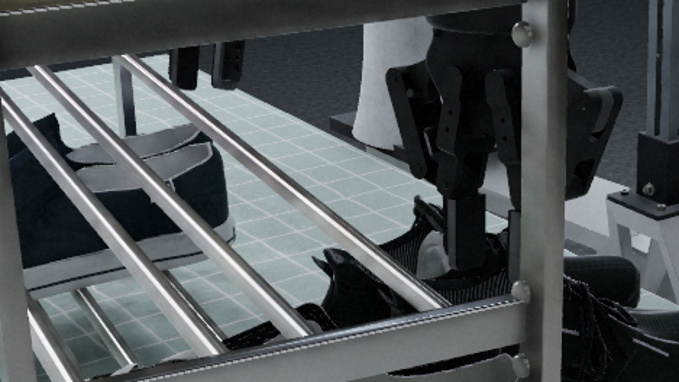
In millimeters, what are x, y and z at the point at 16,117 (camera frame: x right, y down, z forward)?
(-195, -44, 956)

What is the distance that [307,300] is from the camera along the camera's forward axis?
121.9 centimetres

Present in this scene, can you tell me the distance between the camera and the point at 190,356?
0.775 meters

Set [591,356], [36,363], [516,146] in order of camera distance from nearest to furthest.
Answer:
[516,146]
[591,356]
[36,363]

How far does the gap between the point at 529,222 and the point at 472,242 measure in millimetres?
169

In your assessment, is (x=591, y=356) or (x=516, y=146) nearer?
(x=516, y=146)

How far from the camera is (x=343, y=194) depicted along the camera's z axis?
4.762 feet

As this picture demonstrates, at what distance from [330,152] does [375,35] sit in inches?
4.98

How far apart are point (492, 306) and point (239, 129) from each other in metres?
1.040

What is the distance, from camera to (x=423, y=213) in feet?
3.559

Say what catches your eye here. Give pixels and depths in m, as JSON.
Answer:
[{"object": "metal shoe rack", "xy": [223, 12], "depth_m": 0.552}]

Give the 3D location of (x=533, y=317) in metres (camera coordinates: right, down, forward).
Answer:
(0.080, 0.052, 0.645)

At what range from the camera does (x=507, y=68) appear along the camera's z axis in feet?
2.472

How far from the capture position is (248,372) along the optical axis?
0.602 metres

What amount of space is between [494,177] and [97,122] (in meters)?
0.697

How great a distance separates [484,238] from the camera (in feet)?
2.655

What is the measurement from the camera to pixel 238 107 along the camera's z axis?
68.36 inches

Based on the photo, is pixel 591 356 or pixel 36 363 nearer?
pixel 591 356
